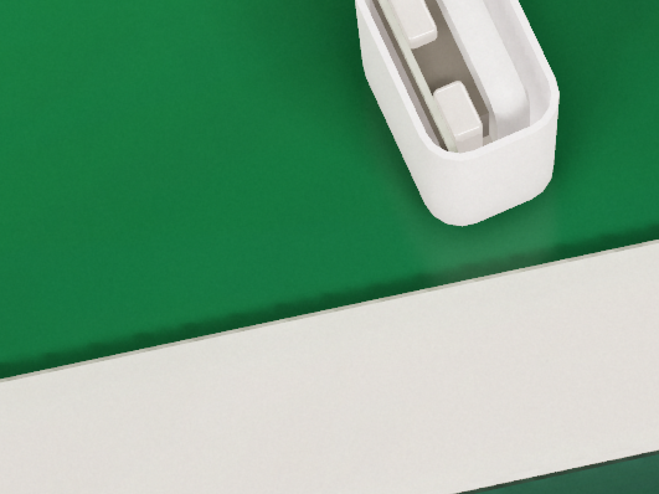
- estimated depth of the spot at pixel (215, 5) (mm): 896
- the spot at pixel (226, 104) z distance from camera (mm): 890
- range to the spot at pixel (77, 51) (mm): 894
